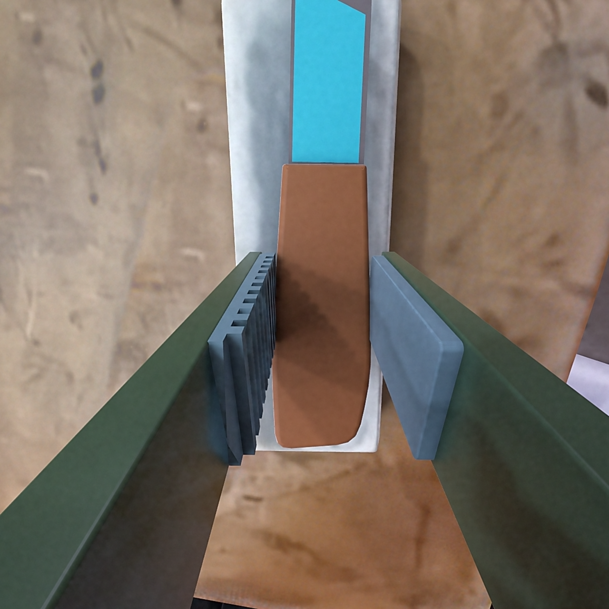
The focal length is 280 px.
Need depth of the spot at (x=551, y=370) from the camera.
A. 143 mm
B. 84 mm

A

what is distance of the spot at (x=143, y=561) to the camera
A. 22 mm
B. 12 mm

A

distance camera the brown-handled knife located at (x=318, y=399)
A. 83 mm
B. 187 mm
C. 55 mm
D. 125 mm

A

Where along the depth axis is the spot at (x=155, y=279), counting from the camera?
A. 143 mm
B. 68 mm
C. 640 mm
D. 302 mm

A

